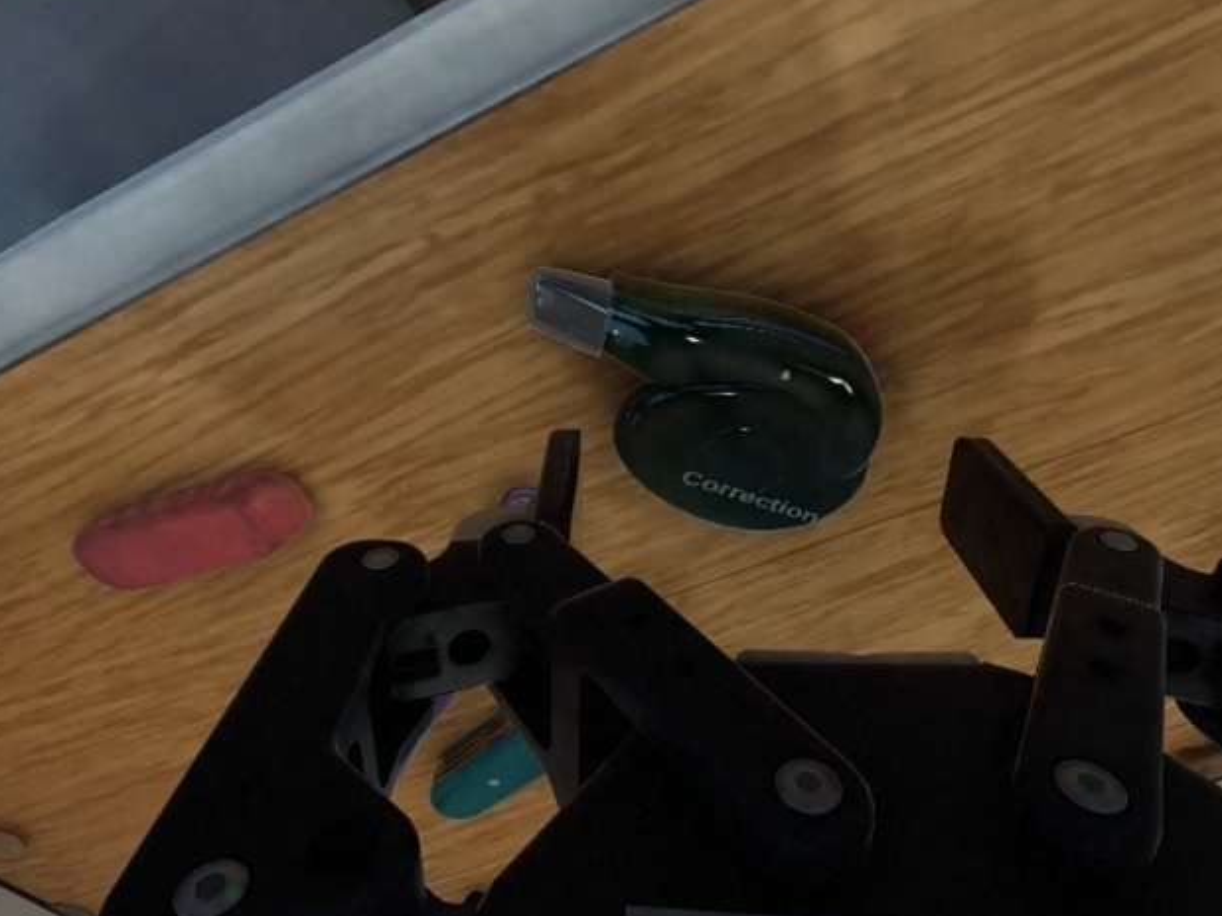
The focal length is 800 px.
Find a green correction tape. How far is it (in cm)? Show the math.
Location: (757, 425)
Endpoints: (679, 510), (715, 290)
Apparent size = √((715 - 679)² + (510 - 290)²) = 223 px
Real size ≈ 5.1 cm
Distance from the camera = focal length × real size / apparent size = 800 × 5.1 / 223 = 18.3 cm
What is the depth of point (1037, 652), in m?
0.244
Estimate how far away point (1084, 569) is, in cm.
11.1
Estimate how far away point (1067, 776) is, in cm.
7.2
